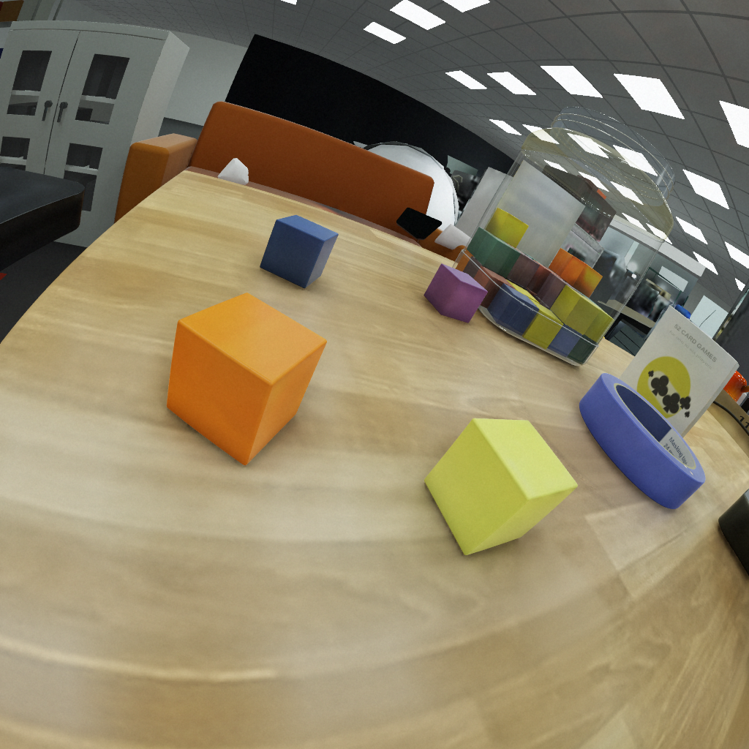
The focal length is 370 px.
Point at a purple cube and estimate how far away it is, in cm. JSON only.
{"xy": [465, 300], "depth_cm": 22.5}
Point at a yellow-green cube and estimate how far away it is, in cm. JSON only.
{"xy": [477, 490], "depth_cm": 8.5}
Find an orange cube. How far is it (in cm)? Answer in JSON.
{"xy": [238, 398], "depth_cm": 7.1}
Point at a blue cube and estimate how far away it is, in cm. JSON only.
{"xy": [301, 256], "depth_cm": 16.2}
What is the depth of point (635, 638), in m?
0.078
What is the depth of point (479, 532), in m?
0.082
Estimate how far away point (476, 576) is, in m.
0.082
